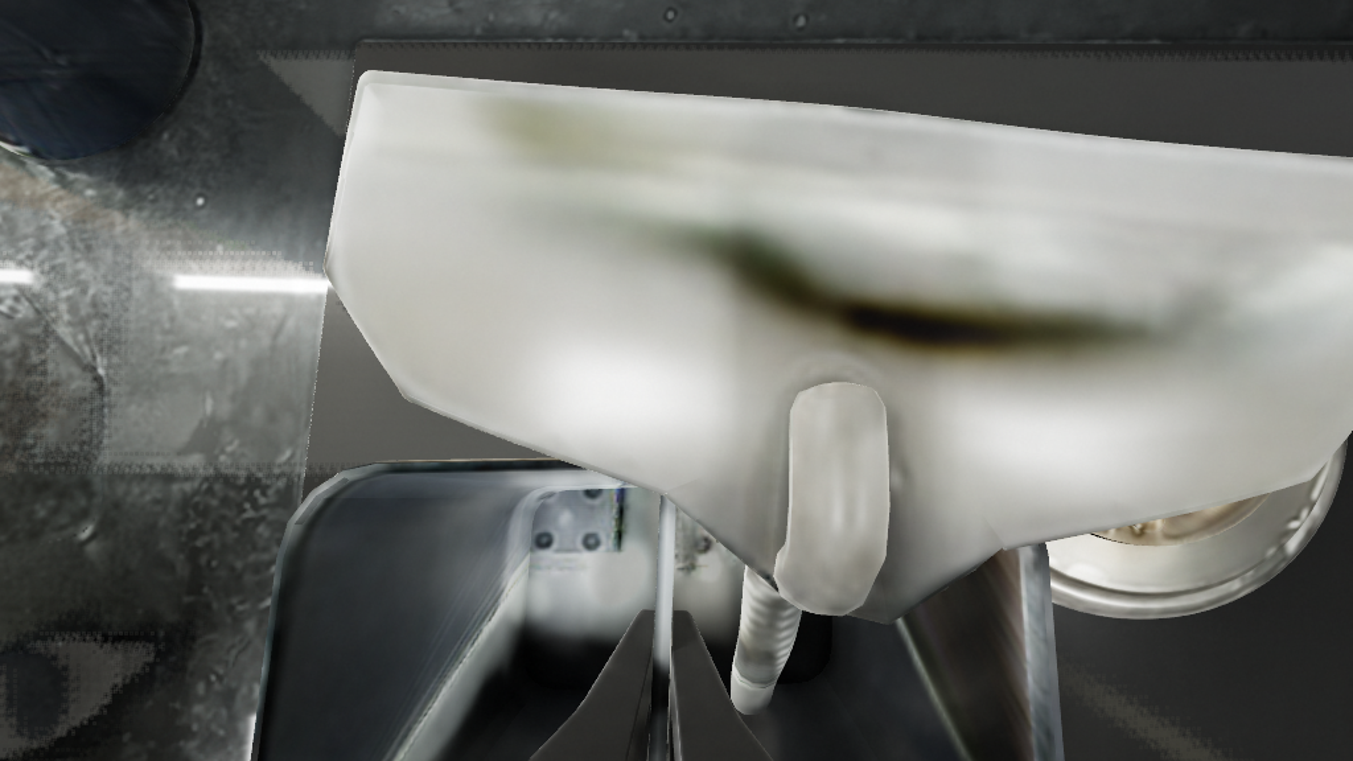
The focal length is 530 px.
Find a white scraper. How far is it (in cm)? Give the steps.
Pixel: (929, 377)
Edge pixels: (392, 379), (1335, 450)
Size in the image = sqrt((1335 - 392)^2 + (450 - 379)^2) = 946 px
True size ≈ 13.2 cm
Distance from the camera = focal length * true size / size in the image = 530 * 13.2 / 946 = 7.4 cm
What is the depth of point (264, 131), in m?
0.255
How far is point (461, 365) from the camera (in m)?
0.077
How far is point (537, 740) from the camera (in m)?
0.150
